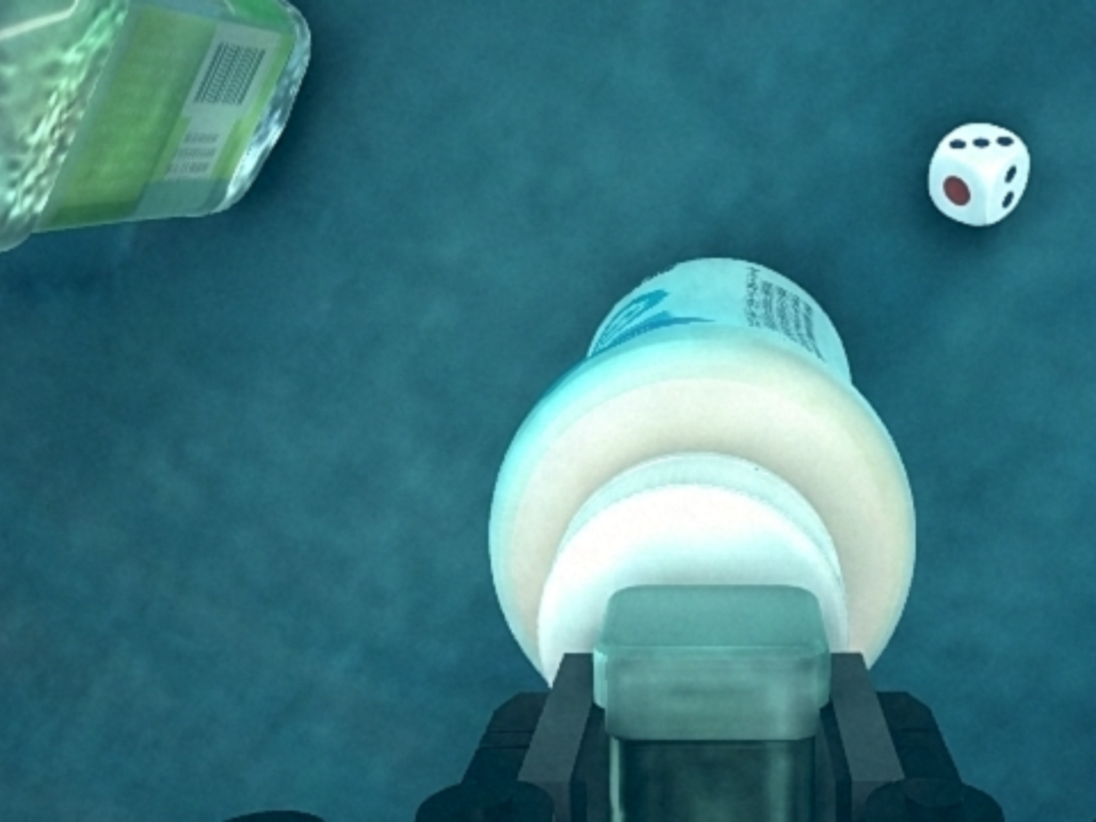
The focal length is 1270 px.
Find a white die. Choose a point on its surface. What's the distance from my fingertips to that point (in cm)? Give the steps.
Where the fingertips would meet: at (712, 751), depth ≈ 15.1 cm
White die: at (989, 160), depth ≈ 28.8 cm
Forward = object depth − fingertip depth = 28.8 − 15.1 = 13.7 cm
Right of the fingertips ≈ 6.2 cm
Down from the fingertips ≈ -9.7 cm
Total distance = √(forward² + right² + down²) = √(13.7² + 6.2² + (-9.7)²) = 17.9 cm
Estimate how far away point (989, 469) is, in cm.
32.8
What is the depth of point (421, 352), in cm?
32.4
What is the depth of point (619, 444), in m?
0.180
